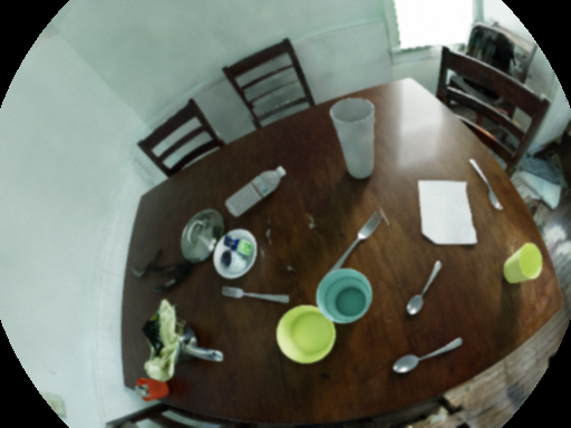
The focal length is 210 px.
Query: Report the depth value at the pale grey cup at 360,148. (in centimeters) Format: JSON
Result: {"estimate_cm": 43.4}
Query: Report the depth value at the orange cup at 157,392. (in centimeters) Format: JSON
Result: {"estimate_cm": 37.9}
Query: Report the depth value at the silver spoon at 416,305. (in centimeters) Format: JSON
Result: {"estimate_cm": 34.4}
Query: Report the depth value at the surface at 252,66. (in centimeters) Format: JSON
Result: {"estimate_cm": 101.4}
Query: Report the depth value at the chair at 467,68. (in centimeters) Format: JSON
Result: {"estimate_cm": 40.0}
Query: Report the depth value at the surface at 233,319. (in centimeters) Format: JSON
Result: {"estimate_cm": 48.3}
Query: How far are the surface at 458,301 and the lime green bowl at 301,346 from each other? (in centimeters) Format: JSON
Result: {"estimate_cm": 35.6}
